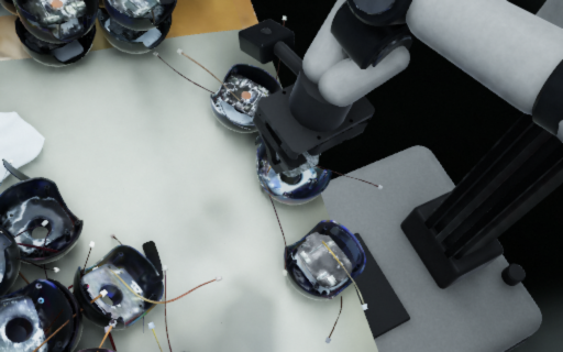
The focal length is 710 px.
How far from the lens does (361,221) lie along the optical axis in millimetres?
1446

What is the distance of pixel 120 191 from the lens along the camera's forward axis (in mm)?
754

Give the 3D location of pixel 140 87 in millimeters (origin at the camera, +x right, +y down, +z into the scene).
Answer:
(-165, -103, 823)

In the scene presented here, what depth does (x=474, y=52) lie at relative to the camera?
49.3 cm

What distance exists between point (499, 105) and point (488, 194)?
845 millimetres

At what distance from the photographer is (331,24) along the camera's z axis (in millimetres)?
602

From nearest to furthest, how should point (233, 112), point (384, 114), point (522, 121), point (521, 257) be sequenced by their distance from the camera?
1. point (233, 112)
2. point (522, 121)
3. point (521, 257)
4. point (384, 114)

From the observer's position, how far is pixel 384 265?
1.409m

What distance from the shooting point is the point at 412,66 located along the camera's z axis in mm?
1954

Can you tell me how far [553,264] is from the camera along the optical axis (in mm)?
1743

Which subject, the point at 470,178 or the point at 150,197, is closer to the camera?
the point at 150,197

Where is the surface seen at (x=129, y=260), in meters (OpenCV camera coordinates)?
(-0.151, 0.083, 0.699)

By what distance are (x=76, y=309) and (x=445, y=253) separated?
2.875 ft

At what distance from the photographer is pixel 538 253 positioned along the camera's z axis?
1748 mm

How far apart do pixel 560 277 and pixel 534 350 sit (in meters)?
0.213

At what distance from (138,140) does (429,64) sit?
134.2 centimetres

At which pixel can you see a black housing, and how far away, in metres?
(145, 289), 0.697 metres

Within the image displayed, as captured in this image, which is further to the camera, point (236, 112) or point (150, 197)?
point (236, 112)
